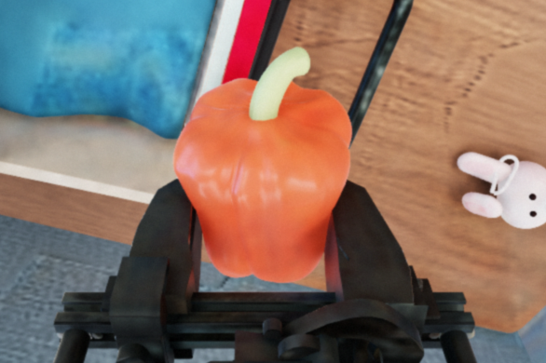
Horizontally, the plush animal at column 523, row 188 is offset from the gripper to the right.
